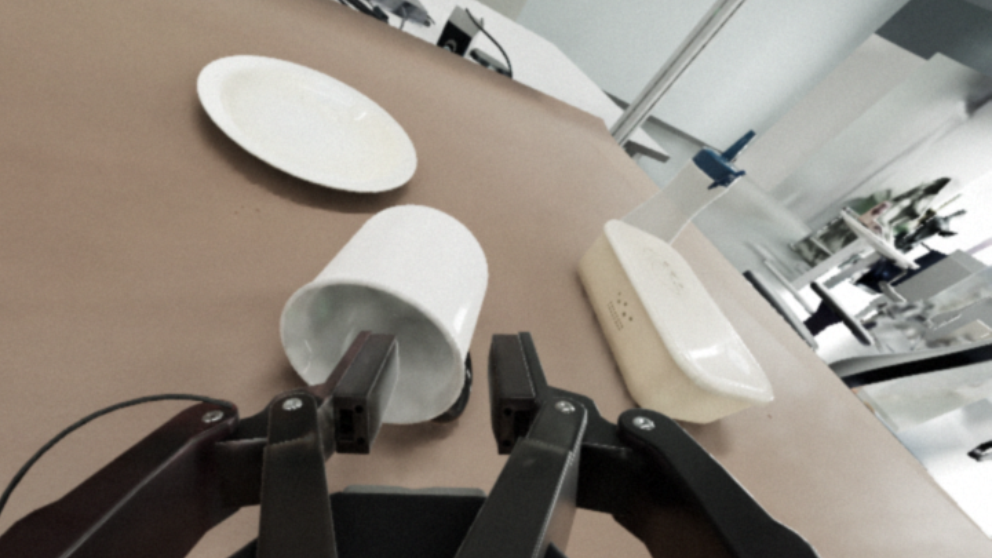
the cream lidded food box at (634, 360) offset from fingertips along pointing direction = 17 cm
the translucent sauce bottle at (659, 212) forward distance from tips along the tool axis = 37 cm
forward gripper travel left to the white plate at (313, 121) = 24 cm
